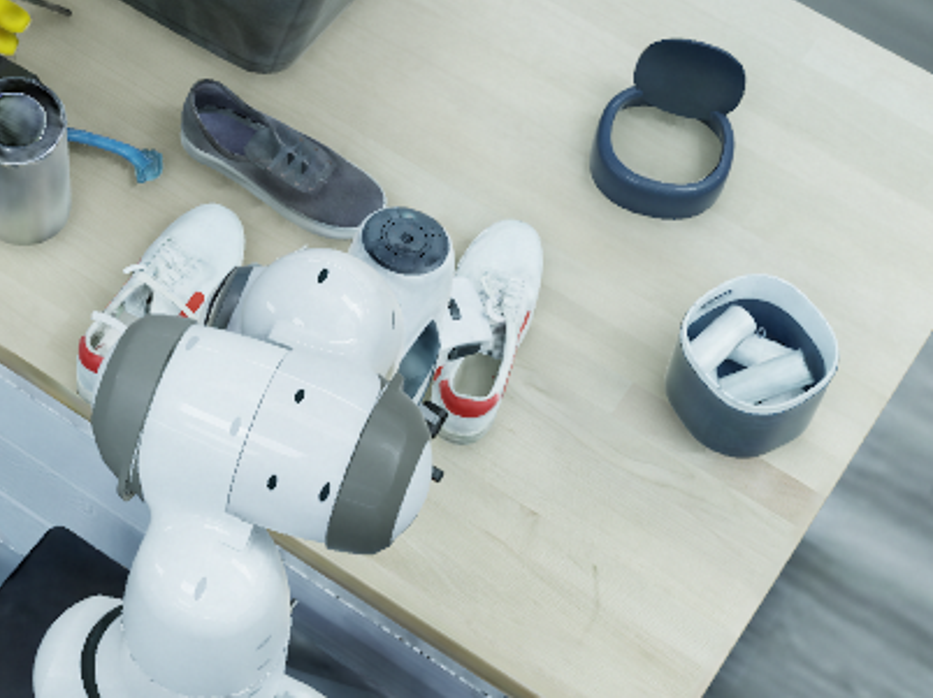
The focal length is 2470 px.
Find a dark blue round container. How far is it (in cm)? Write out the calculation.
Pixel: (760, 297)
Edges: (708, 448), (790, 283)
Size in pixels = √((790 − 708)² + (448 − 283)²) = 184 px
True size ≈ 17.1 cm
Distance = focal length × true size ÷ size in pixels = 2470 × 17.1 ÷ 184 = 229.5 cm
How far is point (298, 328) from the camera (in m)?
1.577
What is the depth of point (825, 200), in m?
2.452
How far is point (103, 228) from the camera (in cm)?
242.2
